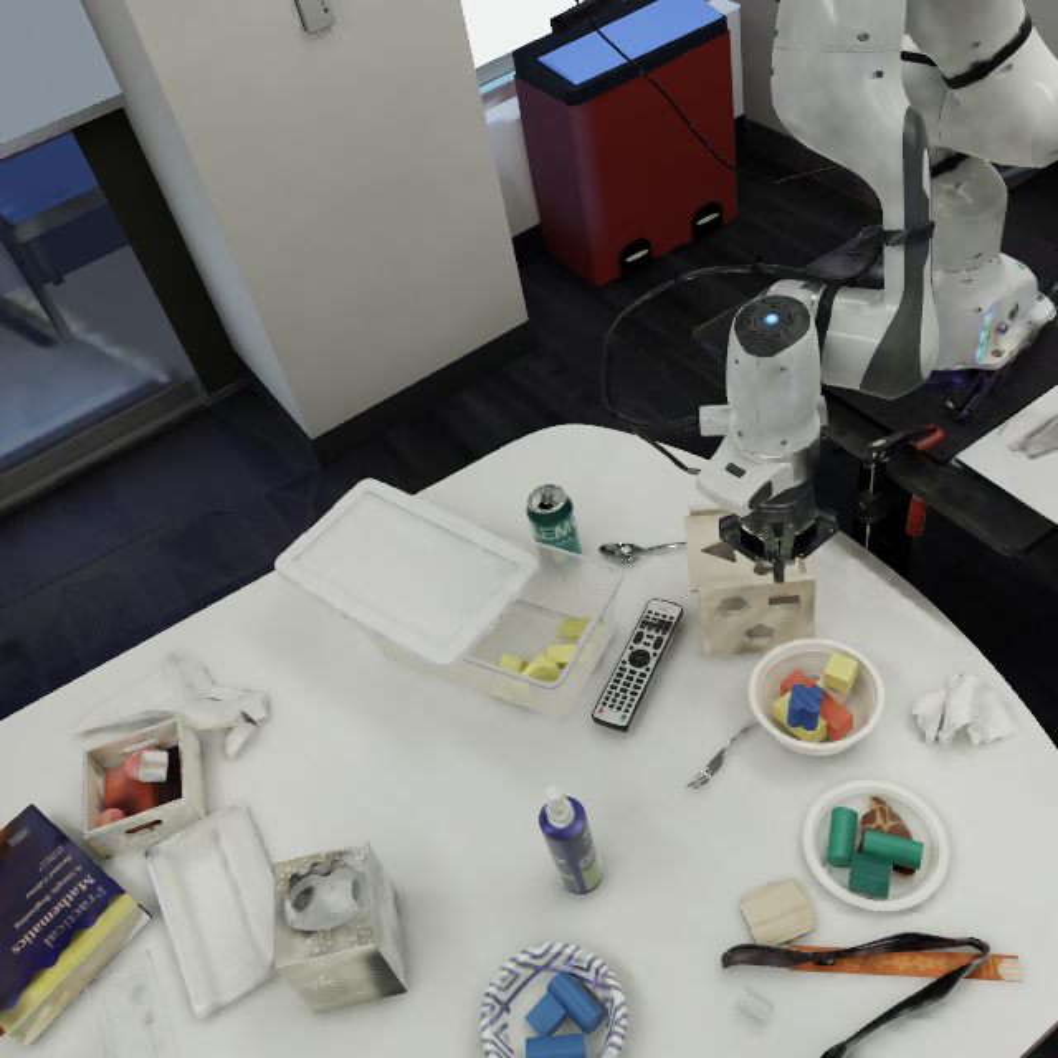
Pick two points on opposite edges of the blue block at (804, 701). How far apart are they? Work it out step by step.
Physical size ≈ 4.8 cm
Opposite edges: (801, 727), (807, 687)
Size in pixels = √((807 − 801)² + (727 − 687)²) = 40 px
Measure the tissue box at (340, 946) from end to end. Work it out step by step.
Physical size ≈ 17.1 cm
Opposite edges: (318, 853), (354, 1004)
Size in pixels = √((354 − 318)² + (1004 − 853)²) = 155 px
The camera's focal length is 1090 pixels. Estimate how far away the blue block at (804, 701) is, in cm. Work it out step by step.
Depth = focal length × physical size ÷ size in pixels = 1090 × 4.8 ÷ 40 = 130.8 cm
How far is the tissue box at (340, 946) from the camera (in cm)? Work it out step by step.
Depth = focal length × physical size ÷ size in pixels = 1090 × 17.1 ÷ 155 = 120.3 cm
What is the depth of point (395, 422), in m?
3.010
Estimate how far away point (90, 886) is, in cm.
130.0
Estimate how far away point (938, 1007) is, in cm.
108.5
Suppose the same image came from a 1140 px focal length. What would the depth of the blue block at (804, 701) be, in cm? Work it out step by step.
Depth = focal length × physical size ÷ size in pixels = 1140 × 4.8 ÷ 40 = 136.8 cm
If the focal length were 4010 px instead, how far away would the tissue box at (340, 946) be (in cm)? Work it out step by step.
Depth = focal length × physical size ÷ size in pixels = 4010 × 17.1 ÷ 155 = 442.4 cm
